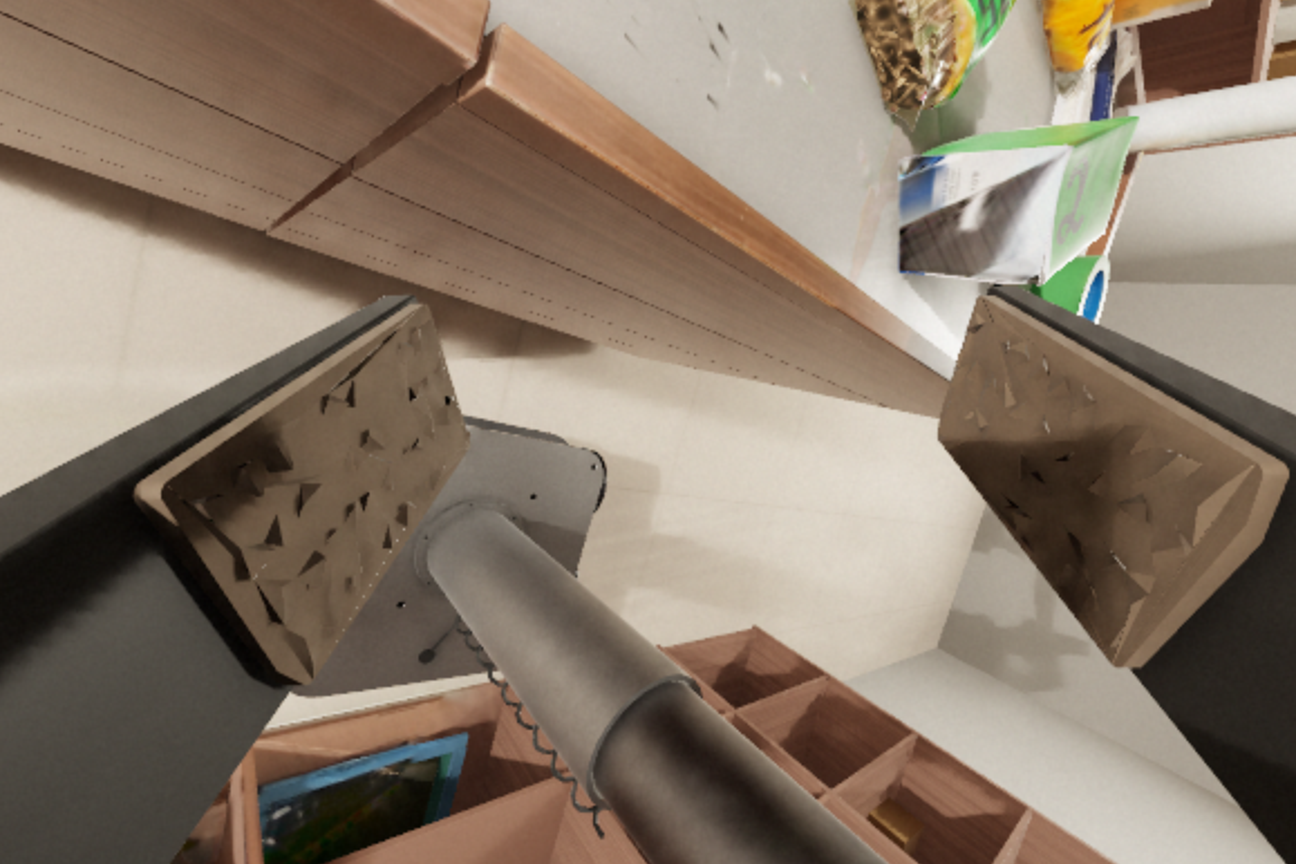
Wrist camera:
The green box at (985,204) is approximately 155 millimetres in width.
